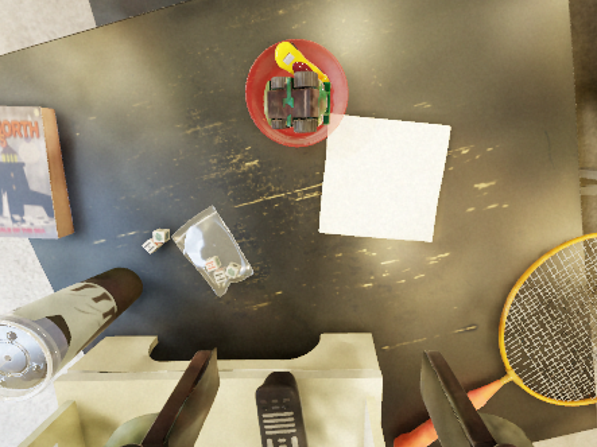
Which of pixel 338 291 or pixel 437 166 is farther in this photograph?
pixel 338 291

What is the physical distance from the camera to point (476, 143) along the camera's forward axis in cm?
34.7

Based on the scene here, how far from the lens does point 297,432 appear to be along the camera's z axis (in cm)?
33.9

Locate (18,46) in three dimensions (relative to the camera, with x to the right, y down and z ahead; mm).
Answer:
(-721, -467, 763)

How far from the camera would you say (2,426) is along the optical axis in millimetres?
1071

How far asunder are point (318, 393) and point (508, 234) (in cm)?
34.8

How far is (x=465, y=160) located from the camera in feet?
1.161

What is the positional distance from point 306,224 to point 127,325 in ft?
1.066

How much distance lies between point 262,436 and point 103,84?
0.490 metres

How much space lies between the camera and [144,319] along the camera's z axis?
458 millimetres

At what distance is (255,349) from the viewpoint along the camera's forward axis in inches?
17.93

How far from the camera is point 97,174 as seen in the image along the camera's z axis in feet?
1.337

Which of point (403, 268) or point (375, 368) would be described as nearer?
point (375, 368)

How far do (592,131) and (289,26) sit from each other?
0.908 meters

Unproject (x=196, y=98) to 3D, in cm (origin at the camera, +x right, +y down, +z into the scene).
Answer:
(-13.2, -16.8, 37.0)

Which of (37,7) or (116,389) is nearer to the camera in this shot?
(116,389)

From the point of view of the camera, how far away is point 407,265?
1.309ft
